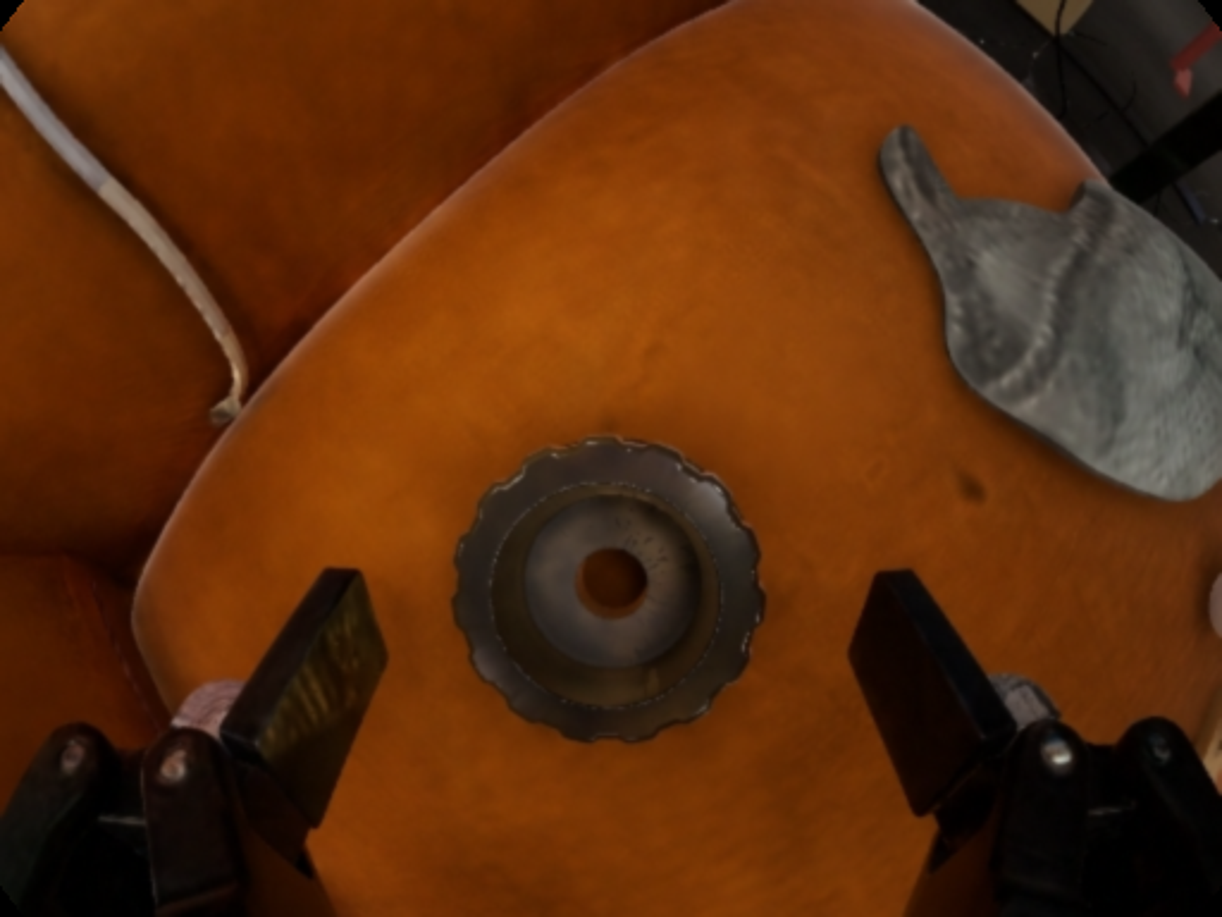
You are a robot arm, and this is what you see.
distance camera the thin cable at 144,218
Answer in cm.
I'd estimate 7 centimetres.
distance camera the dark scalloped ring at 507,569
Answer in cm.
I'd estimate 10 centimetres.
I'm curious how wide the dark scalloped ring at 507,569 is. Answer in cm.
Close to 6 centimetres.
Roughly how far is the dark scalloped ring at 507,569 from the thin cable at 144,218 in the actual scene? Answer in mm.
roughly 115 millimetres
